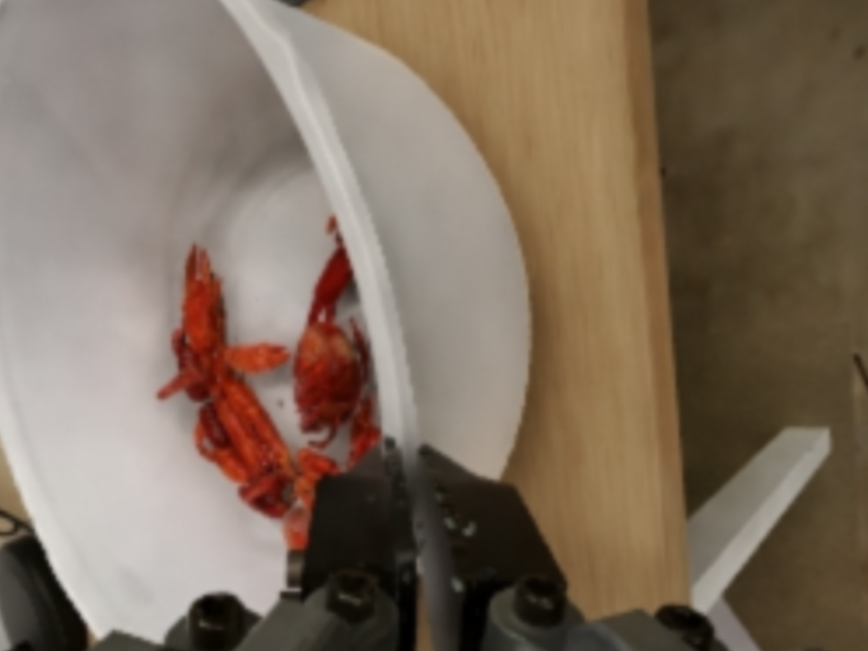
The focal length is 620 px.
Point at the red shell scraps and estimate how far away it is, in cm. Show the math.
Location: (344, 379)
Edges: (326, 322), (336, 429)
Apparent size = sqrt((336 - 326)^2 + (429 - 322)^2) = 107 px
Physical size ≈ 3.8 cm
Distance from the camera = focal length * physical size / apparent size = 620 * 3.8 / 107 = 22.0 cm
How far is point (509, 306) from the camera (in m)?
0.17
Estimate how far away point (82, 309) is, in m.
0.28
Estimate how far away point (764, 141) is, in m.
0.75
